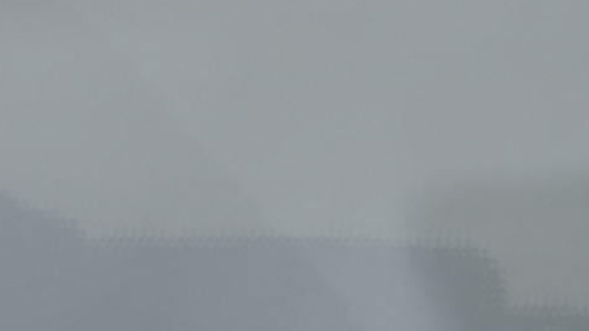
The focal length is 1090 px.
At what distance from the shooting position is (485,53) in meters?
0.064

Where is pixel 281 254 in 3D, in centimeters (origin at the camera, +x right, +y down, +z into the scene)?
(-0.1, 0.5, 6.5)

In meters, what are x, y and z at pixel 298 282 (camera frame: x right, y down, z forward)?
(0.000, 0.007, 0.065)

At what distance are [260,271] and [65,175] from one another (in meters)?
0.013

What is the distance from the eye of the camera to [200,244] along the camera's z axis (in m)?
0.065

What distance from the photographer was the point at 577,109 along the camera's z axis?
0.064 m

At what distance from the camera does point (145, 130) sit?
0.065m

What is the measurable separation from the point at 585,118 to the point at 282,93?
0.71 inches

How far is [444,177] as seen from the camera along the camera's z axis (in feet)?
0.211

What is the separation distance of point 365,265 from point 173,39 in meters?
0.018

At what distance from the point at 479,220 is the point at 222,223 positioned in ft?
0.050

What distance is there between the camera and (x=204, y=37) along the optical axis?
0.065 metres

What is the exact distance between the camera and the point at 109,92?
0.215 feet

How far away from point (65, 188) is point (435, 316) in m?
0.023

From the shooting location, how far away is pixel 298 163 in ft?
0.213

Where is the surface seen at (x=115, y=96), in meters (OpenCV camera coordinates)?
(-0.011, -0.004, 0.065)

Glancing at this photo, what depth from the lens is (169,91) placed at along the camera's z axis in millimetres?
65
